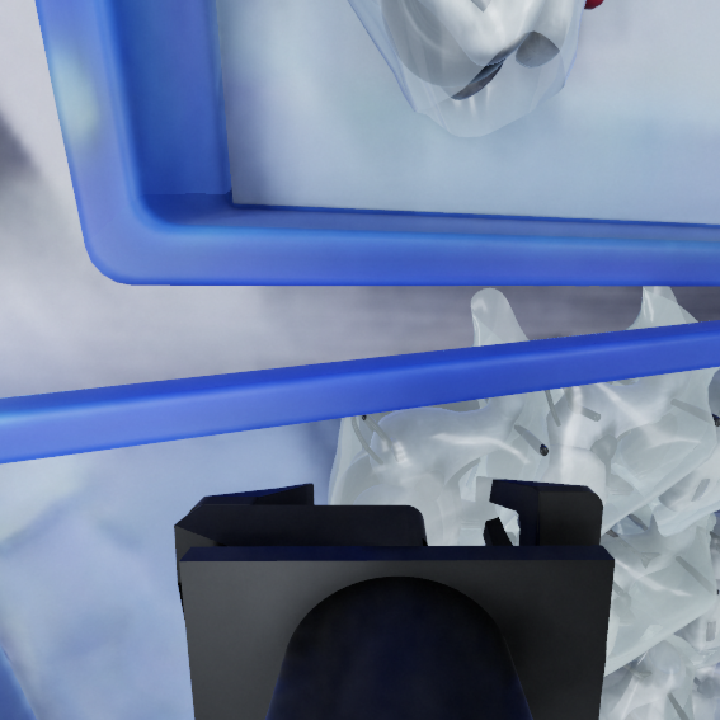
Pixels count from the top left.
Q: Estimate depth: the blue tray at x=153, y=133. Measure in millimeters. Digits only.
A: 123
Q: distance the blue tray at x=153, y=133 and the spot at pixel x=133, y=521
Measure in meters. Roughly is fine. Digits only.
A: 0.19
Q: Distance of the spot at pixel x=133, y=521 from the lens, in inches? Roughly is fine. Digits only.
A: 9
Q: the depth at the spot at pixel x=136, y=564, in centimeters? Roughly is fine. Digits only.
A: 24
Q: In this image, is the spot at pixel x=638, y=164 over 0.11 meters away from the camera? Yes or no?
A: Yes
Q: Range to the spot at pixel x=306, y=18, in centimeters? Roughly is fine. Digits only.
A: 18
